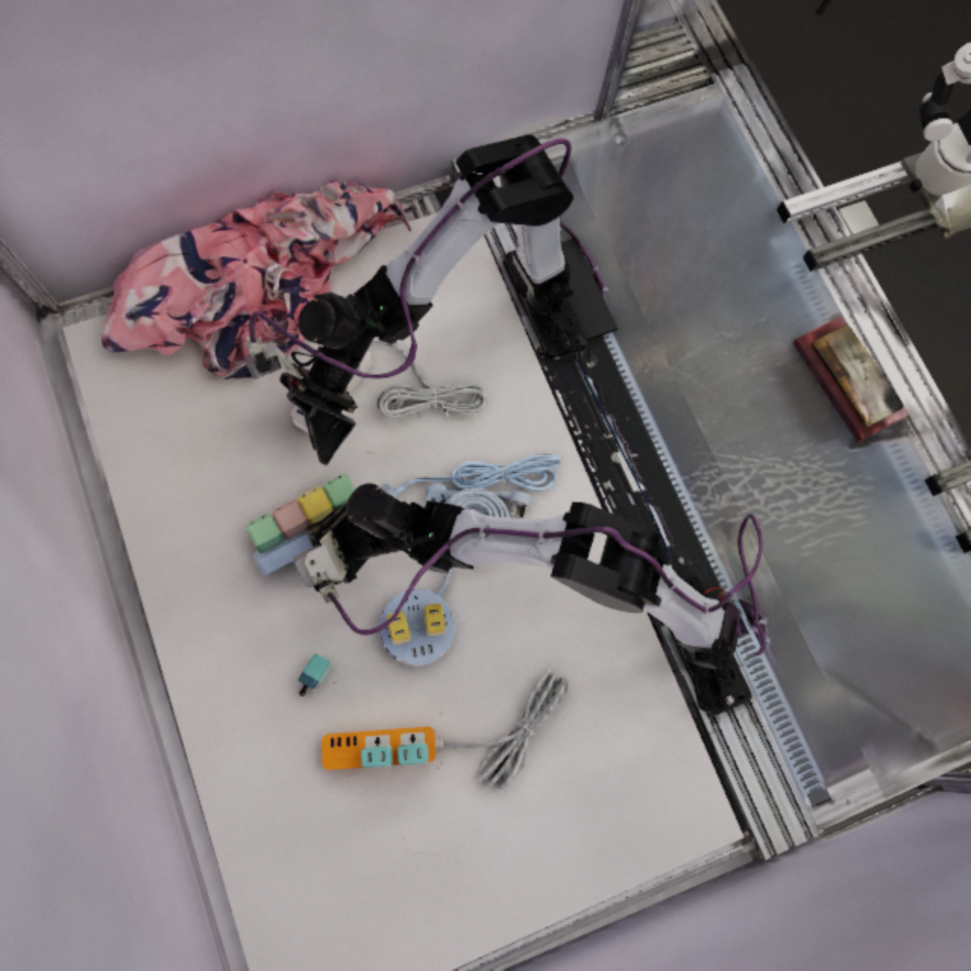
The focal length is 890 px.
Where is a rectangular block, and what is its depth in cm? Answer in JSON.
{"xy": [844, 364], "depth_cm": 145.5}
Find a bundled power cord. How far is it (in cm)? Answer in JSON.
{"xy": [543, 463], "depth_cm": 140.5}
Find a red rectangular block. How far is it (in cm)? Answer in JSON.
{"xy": [804, 349], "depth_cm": 147.3}
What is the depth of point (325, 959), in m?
1.207
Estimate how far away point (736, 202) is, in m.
1.567
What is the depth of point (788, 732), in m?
1.324
